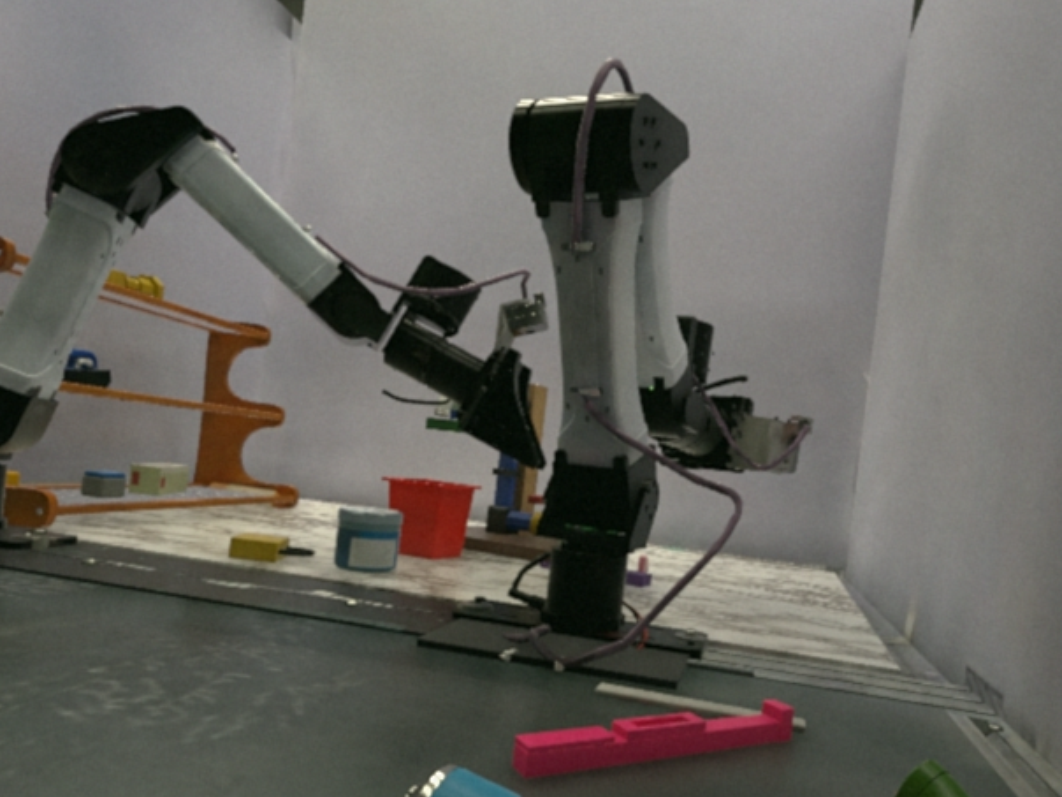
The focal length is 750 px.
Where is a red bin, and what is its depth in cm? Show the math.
Location: (442, 519)
Opposite edges: (426, 559), (431, 480)
Span in pixels = sqrt((431 - 426)**2 + (559 - 480)**2) = 79 px
Physical span ~ 9.6 cm
Depth = focal length * physical span / span in pixels = 750 * 9.6 / 79 = 91.1 cm
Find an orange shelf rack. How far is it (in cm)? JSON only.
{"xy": [225, 475], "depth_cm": 129.5}
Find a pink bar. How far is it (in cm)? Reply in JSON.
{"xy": [639, 745], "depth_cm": 35.6}
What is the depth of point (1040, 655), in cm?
46.4
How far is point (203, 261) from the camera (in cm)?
132.4
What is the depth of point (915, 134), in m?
1.14
